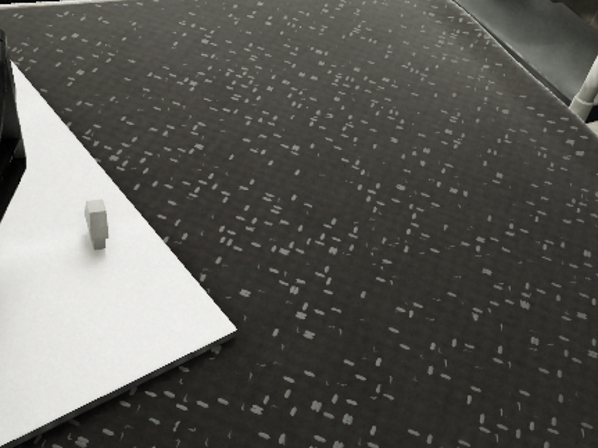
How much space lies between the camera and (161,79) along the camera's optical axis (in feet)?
1.871

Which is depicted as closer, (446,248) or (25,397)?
(25,397)

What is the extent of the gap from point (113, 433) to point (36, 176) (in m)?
0.182

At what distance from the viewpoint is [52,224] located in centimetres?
43.9

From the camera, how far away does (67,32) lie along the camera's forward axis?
596 mm

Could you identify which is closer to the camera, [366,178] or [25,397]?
[25,397]

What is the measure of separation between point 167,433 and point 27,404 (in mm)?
67

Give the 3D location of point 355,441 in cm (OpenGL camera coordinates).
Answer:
(2.8, -10.7, -37.7)

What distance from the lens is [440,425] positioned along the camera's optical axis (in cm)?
39.3

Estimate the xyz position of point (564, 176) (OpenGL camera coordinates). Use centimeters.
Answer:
(19.1, 3.4, -56.6)

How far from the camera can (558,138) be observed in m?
0.601

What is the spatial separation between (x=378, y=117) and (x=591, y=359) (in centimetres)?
23.6

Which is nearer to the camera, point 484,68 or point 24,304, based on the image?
point 24,304

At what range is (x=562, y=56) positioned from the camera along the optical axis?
1419mm

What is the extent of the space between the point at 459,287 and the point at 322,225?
92mm

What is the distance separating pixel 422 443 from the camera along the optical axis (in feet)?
1.256

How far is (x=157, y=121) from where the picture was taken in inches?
20.98
